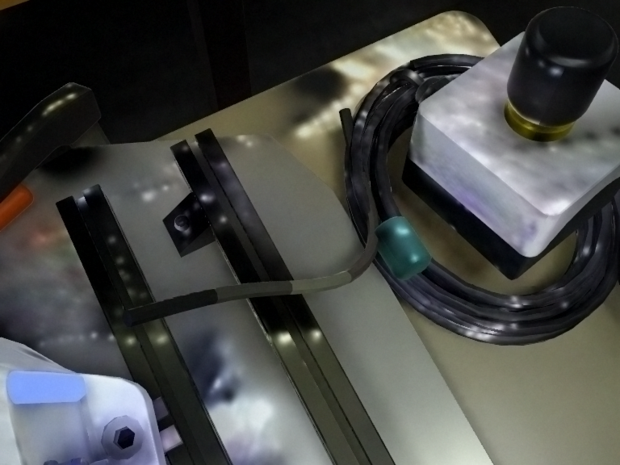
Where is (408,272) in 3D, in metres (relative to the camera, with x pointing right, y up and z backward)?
(0.046, -0.018, -0.330)

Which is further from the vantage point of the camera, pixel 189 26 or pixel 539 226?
pixel 189 26

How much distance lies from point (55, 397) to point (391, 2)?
1.256m

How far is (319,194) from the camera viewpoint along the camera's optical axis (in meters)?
0.371

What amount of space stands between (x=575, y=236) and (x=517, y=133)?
109 mm

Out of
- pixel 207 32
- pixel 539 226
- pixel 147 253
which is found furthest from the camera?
pixel 207 32

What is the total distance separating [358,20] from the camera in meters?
1.359

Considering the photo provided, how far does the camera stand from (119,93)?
1.295 metres

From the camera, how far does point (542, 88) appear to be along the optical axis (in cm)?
26.6

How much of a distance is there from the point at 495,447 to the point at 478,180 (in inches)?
5.30

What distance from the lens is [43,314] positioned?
0.348 meters

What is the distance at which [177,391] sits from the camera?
0.316 m

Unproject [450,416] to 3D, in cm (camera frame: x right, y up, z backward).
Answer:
(6.6, -8.6, -33.5)

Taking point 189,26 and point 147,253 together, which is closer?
point 147,253

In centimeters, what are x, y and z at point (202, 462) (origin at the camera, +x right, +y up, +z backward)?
(-4.7, -10.1, -31.1)

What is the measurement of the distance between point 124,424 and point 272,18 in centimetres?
117.4

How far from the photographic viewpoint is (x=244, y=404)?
13.21 inches

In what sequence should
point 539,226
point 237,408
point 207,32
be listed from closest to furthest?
point 539,226, point 237,408, point 207,32

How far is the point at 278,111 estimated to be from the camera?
40.1 cm

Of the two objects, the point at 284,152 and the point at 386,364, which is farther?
the point at 284,152

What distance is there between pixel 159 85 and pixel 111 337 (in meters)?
1.024

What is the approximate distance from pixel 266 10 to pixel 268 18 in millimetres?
19

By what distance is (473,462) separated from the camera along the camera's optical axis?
0.329 m
